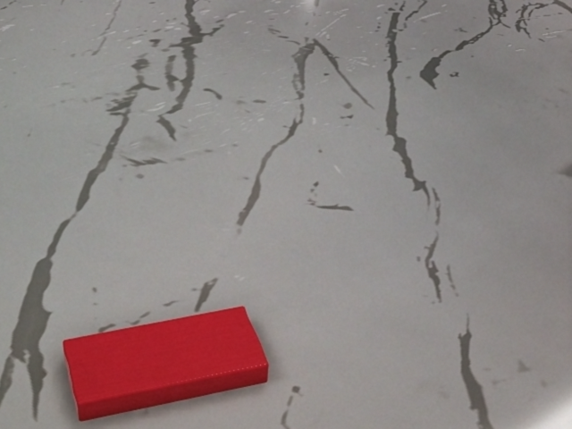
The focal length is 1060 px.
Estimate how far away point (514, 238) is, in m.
0.282
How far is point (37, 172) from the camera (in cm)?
29.9
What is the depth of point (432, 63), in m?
0.348
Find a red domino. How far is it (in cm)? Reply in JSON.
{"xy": [145, 382], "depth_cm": 23.3}
